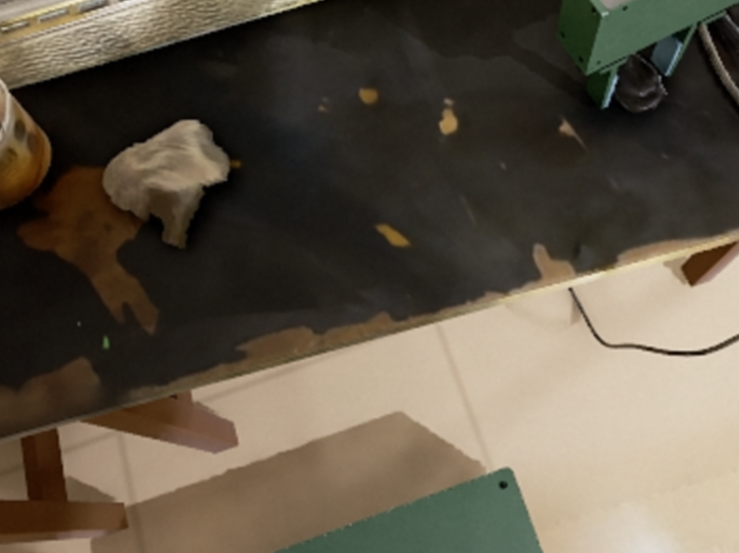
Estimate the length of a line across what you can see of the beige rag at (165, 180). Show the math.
Physical size ≈ 9.7 cm
Opposite edges: (138, 216), (206, 128)
Apparent size = √((206 − 138)² + (216 − 128)²) = 111 px
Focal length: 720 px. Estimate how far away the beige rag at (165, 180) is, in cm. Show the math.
Depth = focal length × physical size ÷ apparent size = 720 × 9.7 ÷ 111 = 62.9 cm
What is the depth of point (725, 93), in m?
0.649
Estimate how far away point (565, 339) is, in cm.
132.4
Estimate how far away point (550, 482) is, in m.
1.235
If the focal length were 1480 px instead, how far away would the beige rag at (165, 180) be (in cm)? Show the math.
Depth = focal length × physical size ÷ apparent size = 1480 × 9.7 ÷ 111 = 129.3 cm
